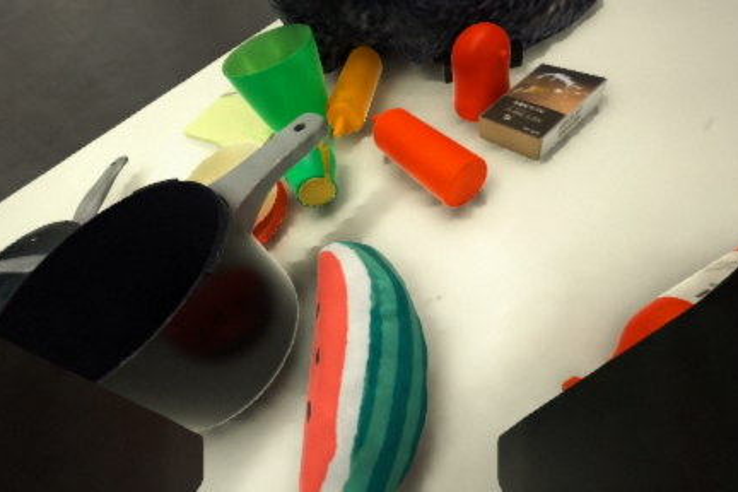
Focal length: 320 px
move to the green cup located at column 294, row 89 in tool frame: 5.7 cm to the left, 17.3 cm up, 16.6 cm forward
the small printed food box located at column 530, row 134 in-plane TCP correction: 10.7 cm to the right, 12.6 cm up
closer to gripper tips (the point at column 303, row 277, the orange-yellow toy located at column 369, row 65): the point at column 303, row 277
nearer to end effector the watermelon plushie located at column 347, row 417 vs the black saucepan located at column 192, row 354: the watermelon plushie
lateral correction for the point at column 301, row 29: left
